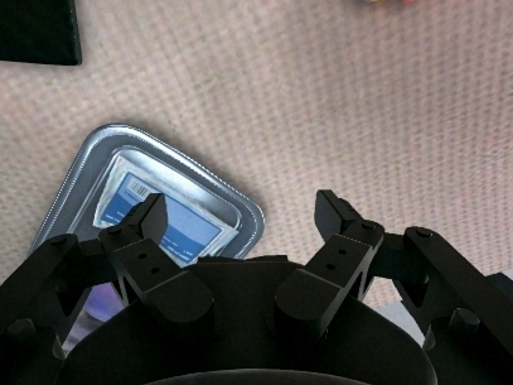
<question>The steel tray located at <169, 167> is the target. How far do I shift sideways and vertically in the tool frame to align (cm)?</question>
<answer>left: 7.0, then down: 1.2</answer>
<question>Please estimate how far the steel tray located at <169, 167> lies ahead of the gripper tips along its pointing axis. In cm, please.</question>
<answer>10.8</answer>
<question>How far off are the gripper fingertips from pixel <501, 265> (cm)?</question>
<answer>39.8</answer>
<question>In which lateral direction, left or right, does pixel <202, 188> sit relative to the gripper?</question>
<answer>left</answer>
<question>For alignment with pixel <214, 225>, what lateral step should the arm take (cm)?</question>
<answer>left: 2.7</answer>
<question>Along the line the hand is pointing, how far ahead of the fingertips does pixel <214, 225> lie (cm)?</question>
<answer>10.5</answer>
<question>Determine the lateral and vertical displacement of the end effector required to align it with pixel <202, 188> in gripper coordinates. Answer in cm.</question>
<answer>left: 3.9, then down: 3.6</answer>
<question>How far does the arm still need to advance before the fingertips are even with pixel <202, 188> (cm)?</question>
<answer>10.9</answer>
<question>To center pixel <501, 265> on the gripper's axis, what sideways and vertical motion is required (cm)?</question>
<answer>right: 34.1, then down: 15.6</answer>
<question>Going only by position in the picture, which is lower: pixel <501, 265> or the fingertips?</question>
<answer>pixel <501, 265></answer>
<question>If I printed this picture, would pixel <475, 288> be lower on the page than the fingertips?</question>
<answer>yes</answer>
